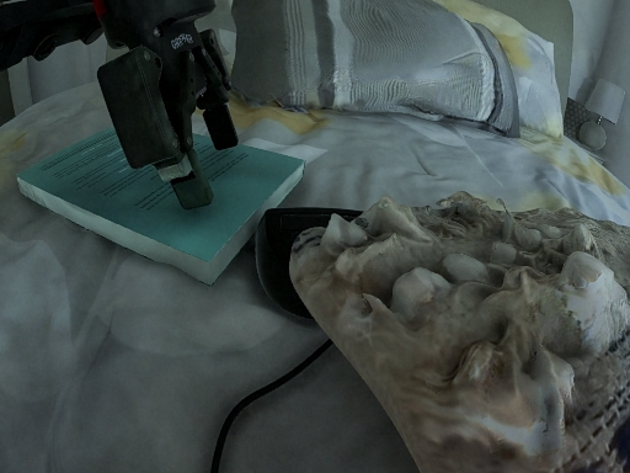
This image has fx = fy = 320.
Question: Looking at this photo, what's the depth of pixel column 420, row 40? (in millimetres) Just the number.
Answer: 495

Question: How far away from the viewer does the bedside lamp at pixel column 607, row 95 sit? (in millimetres) Just the number.
Answer: 859

Question: Give me the depth of pixel column 268, row 60. (in millimetres) Just the number.
Answer: 448

Question: Would you say pixel column 379, row 102 sits under 1000 mm away from the camera? (yes/no)
Answer: Yes

Question: Estimate how far from the lens pixel column 420, row 298 is. (in millimetres) Just the number.
Answer: 91

Question: How far off is pixel column 207, row 21 from whoever took this picture? (in millimetres) Just the number.
Answer: 611

Question: What's the as-the-crow-flies distance from the bedside lamp at pixel column 607, row 95 to pixel column 60, row 362? (in millimetres) Just the number.
Answer: 1704

Question: Guess how far pixel column 60, row 362 is from the lens. (in millimetres) Just the number.
Answer: 123

